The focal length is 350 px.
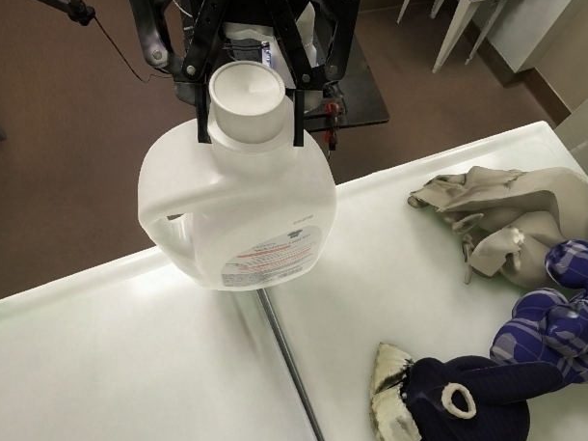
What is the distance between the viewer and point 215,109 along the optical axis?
227mm

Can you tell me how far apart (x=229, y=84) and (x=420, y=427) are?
0.445 meters

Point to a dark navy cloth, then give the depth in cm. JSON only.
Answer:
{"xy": [467, 397], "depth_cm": 36.5}

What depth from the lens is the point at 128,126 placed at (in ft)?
6.624

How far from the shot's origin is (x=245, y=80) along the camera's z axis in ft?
0.761

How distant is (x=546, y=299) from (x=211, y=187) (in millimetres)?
455

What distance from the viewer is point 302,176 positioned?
283mm

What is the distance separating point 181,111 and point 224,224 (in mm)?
1955

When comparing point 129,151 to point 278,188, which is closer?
point 278,188

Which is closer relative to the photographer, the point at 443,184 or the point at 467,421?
the point at 467,421

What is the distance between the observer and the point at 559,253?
0.443 metres

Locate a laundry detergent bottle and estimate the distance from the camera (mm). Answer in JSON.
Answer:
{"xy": [258, 196], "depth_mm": 275}

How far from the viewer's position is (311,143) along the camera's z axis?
318 millimetres

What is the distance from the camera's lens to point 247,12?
0.228m

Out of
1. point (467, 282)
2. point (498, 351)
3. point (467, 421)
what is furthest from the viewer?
point (467, 282)

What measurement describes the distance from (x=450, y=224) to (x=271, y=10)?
474 mm

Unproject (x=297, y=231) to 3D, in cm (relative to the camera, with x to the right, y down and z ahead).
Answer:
(0.6, 1.1, 33.2)

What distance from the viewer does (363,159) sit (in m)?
2.000

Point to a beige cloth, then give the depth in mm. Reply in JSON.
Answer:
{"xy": [521, 226], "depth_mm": 504}

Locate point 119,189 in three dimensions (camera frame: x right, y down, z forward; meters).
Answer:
(-0.815, -0.144, 1.861)
